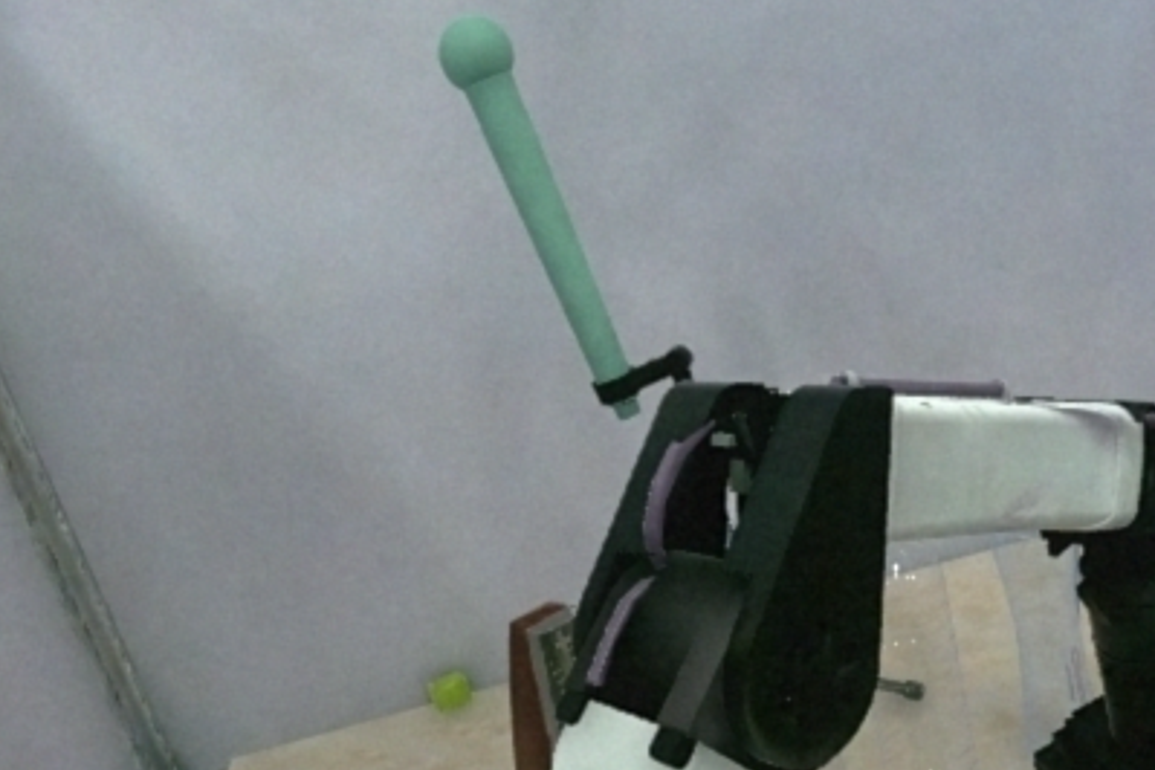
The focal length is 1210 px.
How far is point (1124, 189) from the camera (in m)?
1.062
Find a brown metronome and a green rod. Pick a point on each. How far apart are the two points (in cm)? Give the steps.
Brown metronome: at (528, 759), depth ≈ 75.9 cm
Green rod: at (522, 157), depth ≈ 78.0 cm
Difference across the image ≈ 38.3 cm
Depth difference = 78.0 - 75.9 = 2.1 cm
Straight-line distance = √(difference across the image² + depth difference²) = √(38.3² + 2.1²) = 38.4 cm
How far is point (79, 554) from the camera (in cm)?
102.1
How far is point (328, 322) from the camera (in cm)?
100.5
